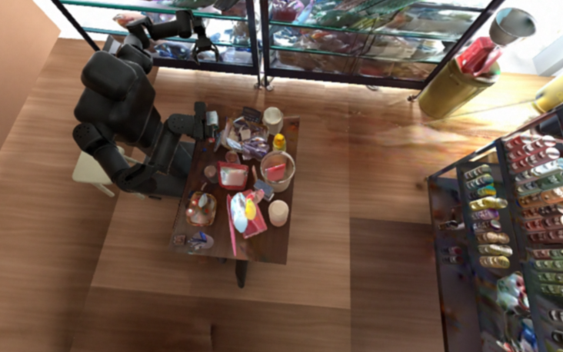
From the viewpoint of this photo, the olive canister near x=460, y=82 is 1.95 m away.
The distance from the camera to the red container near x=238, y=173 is 1.28 m.
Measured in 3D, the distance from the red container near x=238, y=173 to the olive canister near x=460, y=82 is 1.94 m.
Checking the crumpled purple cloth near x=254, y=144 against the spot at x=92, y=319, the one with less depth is the crumpled purple cloth near x=254, y=144.
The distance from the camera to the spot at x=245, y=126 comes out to 1.40 m.
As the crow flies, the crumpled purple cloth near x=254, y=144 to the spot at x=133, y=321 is 1.63 m.
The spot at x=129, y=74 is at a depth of 0.96 m.
